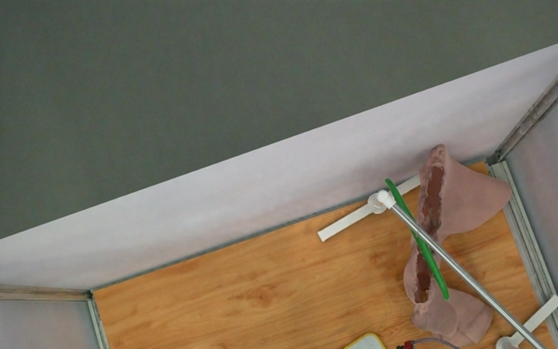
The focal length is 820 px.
Input: What's the depth of the clothes rack seen at (x=540, y=316) in this frame in metres? No need to be exact.
Output: About 2.1 meters
Input: How far does the camera sit from the pink cloth garment seen at (x=481, y=196) in metres? No need to be exact.
Output: About 2.1 meters
Input: how much behind the green hanger seen at (x=432, y=266) is the surface at (x=220, y=28)
Give it in metres. No need to be exact.
Output: About 1.4 meters
Input: does the surface at (x=101, y=284) sit further than 5 meters away from the lens
Output: No
Input: Of the two, the surface at (x=359, y=42) and the surface at (x=5, y=275), which one is farther back?
Output: The surface at (x=359, y=42)
